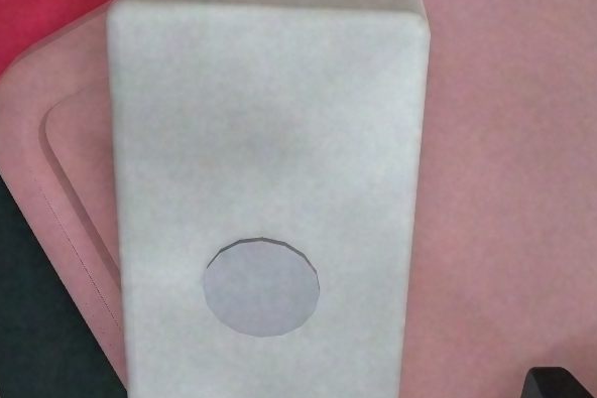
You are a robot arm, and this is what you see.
tool tip to the white block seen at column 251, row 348 along axis	18 millimeters
lateral gap from the gripper to the white block	left 1 millimeter
pixel column 543, row 273 lateral offset from the gripper axis	right 45 millimeters
pixel column 541, row 70 range from camera	136 millimeters
gripper lateral delta to pixel column 541, row 70	right 41 millimeters
